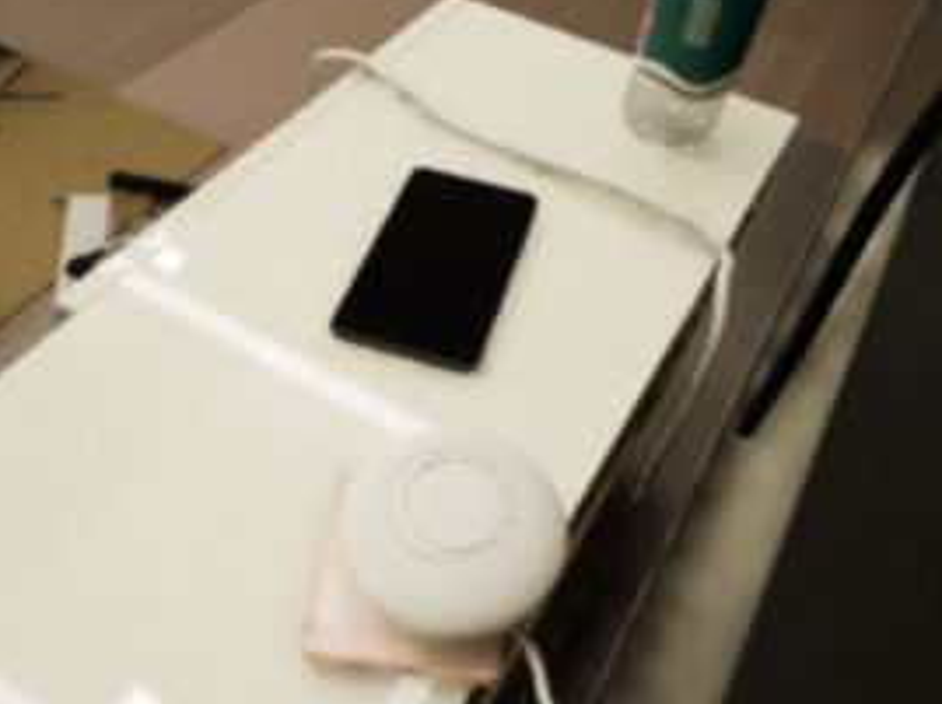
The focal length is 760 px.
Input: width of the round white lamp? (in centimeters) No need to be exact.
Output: 9 centimeters
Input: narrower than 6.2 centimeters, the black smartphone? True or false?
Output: False
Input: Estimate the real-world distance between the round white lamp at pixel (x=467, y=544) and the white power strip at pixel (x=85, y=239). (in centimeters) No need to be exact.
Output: 93 centimeters
